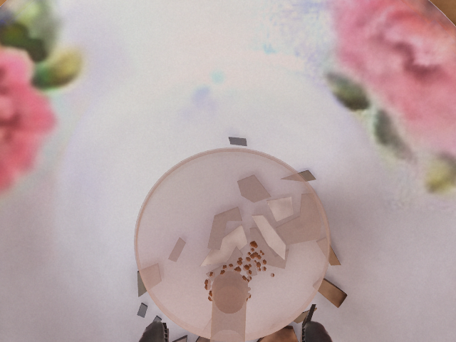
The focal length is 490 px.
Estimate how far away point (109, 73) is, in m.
0.173
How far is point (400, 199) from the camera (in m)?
0.178
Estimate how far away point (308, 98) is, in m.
0.178
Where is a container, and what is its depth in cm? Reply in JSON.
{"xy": [206, 218], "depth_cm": 15.9}
